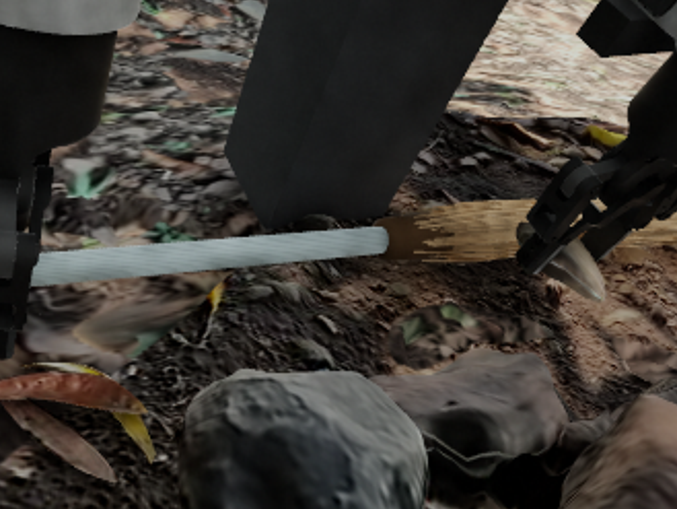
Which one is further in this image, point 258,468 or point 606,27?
point 606,27

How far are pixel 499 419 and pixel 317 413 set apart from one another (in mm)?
132

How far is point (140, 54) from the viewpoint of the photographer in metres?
1.161

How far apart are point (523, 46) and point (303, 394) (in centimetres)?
162.3

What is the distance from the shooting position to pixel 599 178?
0.465 meters

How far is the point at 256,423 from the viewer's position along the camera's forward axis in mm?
307

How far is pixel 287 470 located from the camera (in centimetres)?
29.7

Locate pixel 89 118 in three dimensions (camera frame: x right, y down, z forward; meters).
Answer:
(-0.099, -0.054, 0.242)

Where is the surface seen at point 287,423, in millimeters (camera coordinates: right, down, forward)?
(-27, 82, 307)

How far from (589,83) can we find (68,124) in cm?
148.3

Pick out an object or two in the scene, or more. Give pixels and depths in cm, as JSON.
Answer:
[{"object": "brown leaf", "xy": [79, 454], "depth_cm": 37.0}]

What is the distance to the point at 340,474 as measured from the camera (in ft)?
0.980

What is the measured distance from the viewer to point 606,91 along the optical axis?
151.2 cm

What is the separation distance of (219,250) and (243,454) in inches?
9.76

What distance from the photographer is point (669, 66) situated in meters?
0.448

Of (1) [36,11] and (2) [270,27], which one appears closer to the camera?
(1) [36,11]

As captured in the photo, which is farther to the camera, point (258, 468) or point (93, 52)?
point (258, 468)

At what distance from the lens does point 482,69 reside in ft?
4.932
